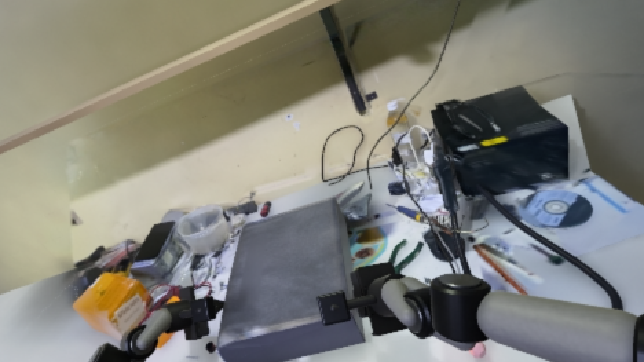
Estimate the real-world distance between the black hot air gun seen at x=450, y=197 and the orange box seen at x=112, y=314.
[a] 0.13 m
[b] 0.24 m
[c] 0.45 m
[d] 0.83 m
[d] 0.83 m

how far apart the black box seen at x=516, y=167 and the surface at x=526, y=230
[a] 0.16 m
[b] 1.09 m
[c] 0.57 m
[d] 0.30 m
[a] 0.16 m

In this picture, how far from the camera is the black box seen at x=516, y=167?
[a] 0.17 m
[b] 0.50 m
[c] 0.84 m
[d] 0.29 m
[c] 0.84 m

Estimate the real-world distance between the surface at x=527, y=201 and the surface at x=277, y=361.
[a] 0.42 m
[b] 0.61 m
[b] 0.61 m

